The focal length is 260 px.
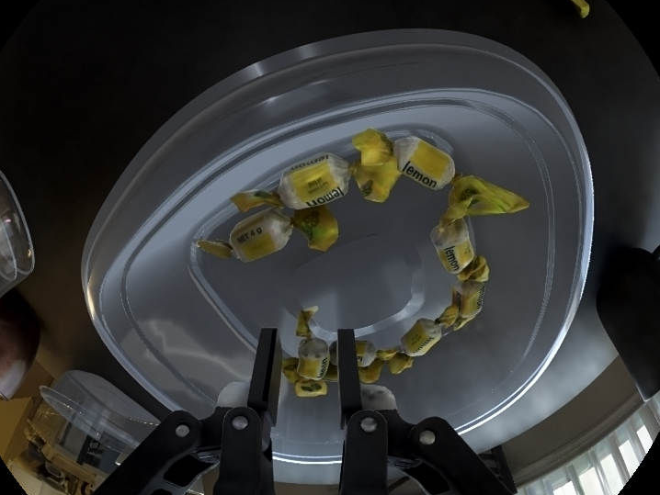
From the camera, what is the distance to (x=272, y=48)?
7.0cm

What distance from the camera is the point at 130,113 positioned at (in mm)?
76

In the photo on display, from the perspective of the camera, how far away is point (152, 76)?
7.0 centimetres

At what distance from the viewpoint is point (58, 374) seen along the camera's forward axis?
216 millimetres

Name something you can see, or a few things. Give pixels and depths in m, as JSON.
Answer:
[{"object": "yellow candy", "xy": [316, 223], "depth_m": 0.092}, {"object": "empty clear container", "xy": [110, 428], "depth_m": 0.147}, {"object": "sweet", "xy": [310, 349], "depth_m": 0.125}]

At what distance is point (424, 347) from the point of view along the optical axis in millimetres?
129

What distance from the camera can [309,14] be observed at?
2.53 inches

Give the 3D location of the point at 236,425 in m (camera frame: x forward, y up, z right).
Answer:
(0.062, -0.053, -0.027)

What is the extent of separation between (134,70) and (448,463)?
0.568 feet

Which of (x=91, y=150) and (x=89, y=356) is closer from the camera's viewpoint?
(x=91, y=150)

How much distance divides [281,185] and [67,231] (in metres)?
0.14

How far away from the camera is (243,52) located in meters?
0.07

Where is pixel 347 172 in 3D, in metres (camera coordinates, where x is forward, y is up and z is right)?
(0.085, 0.025, 0.006)

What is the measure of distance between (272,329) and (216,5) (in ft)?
0.42

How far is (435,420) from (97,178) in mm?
169

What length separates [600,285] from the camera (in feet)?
0.45

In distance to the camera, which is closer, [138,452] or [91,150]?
[138,452]

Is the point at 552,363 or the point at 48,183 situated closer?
the point at 48,183
